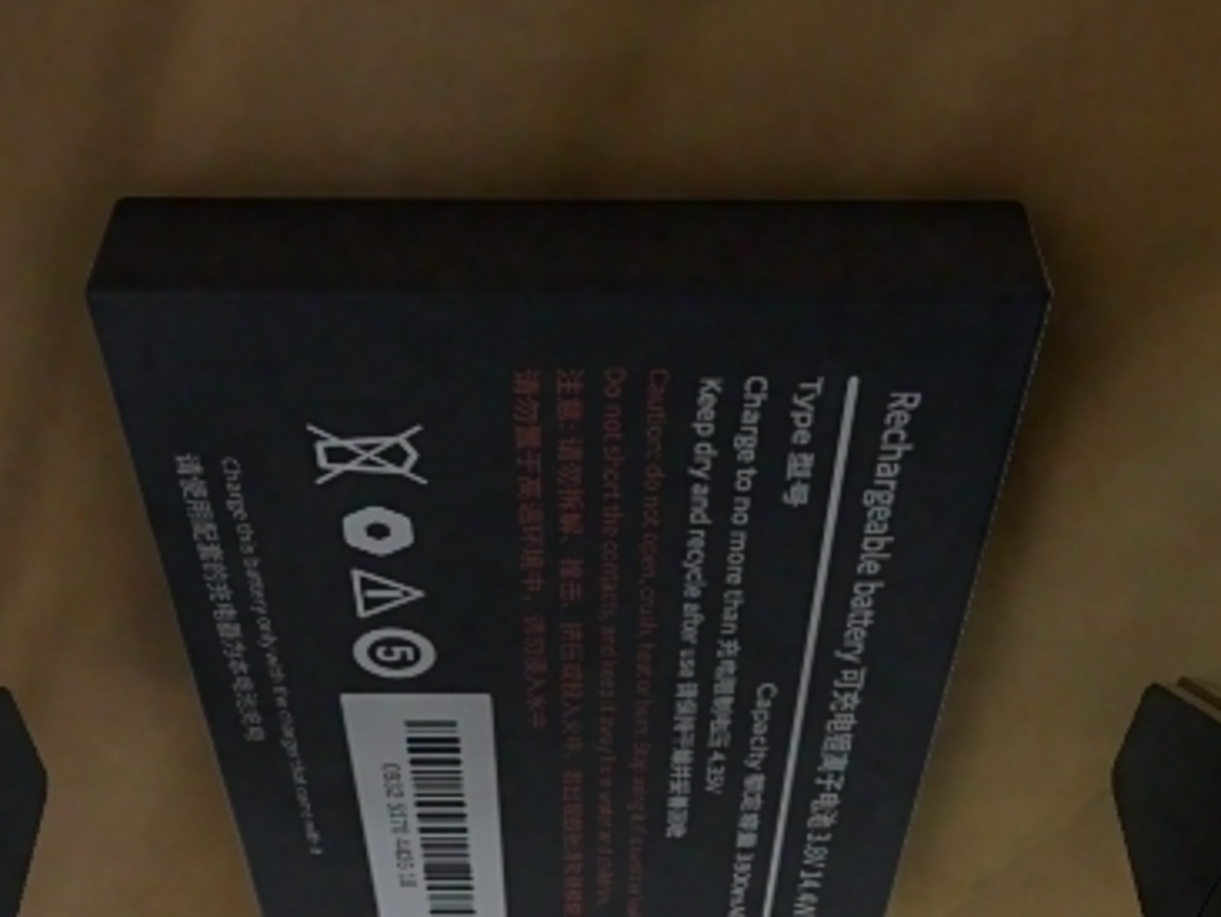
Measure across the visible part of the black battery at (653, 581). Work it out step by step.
Physical size ≈ 4.9 cm
Endpoints: (164, 581), (977, 581)
Apparent size = 977 - 164 = 813 px
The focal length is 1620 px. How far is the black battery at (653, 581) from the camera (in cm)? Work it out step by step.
Depth = focal length * physical size / apparent size = 1620 * 4.9 / 813 = 9.8 cm
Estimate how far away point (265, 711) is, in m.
0.107
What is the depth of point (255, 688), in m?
0.105
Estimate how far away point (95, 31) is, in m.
0.080
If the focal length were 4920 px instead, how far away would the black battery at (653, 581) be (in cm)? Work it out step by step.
Depth = focal length * physical size / apparent size = 4920 * 4.9 / 813 = 29.7 cm
